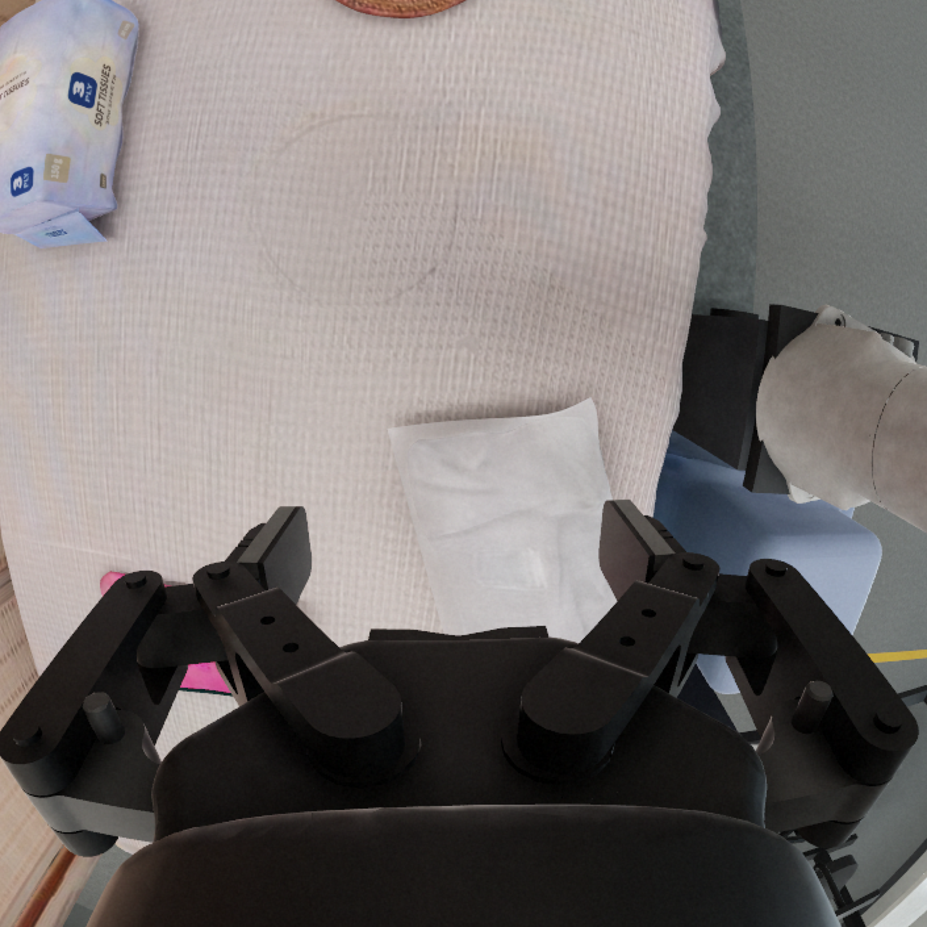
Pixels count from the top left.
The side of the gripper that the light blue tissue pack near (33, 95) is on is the left.
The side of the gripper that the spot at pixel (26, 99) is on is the left.
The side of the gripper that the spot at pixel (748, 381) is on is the right.
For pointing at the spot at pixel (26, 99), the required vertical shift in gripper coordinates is up.
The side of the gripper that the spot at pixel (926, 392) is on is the right.
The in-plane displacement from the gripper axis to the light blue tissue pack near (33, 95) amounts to 321 millimetres left and 258 millimetres up.
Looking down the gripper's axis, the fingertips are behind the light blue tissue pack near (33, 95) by 172 millimetres.
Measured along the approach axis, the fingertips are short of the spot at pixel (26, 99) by 171 millimetres.
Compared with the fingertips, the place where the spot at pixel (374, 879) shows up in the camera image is lower.
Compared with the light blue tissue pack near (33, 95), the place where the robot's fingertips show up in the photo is lower.
